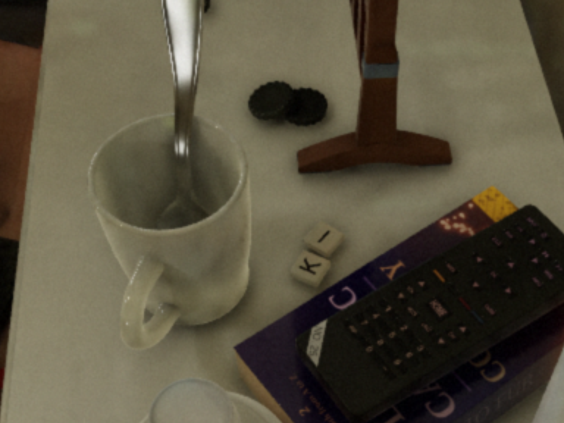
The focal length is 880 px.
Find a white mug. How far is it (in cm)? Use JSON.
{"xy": [216, 247], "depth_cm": 45.2}
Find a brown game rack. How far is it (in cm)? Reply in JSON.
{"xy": [392, 144], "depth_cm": 56.1}
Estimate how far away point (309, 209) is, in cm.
56.3
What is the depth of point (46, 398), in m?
0.49
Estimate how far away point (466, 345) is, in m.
0.45
